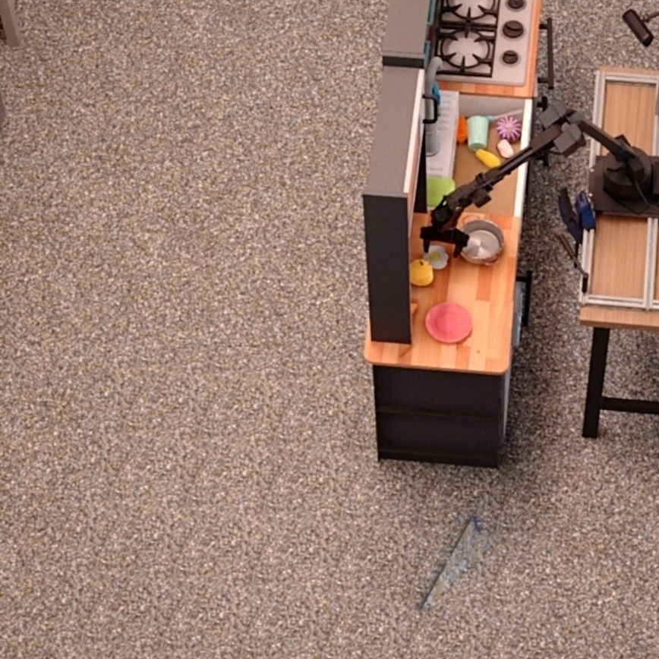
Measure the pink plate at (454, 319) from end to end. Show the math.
Physical span ≈ 9.6 cm
Edge pixels: (425, 322), (472, 322)
Span in pixels = 472 − 425 = 47 px
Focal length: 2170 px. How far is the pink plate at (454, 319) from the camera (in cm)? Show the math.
Depth = focal length × physical span / span in pixels = 2170 × 9.6 / 47 = 443.2 cm
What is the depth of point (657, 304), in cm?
444.8
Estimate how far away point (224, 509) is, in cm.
482.1
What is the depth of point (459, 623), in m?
4.660
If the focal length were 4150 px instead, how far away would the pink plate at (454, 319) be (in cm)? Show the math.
Depth = focal length × physical span / span in pixels = 4150 × 9.6 / 47 = 847.7 cm
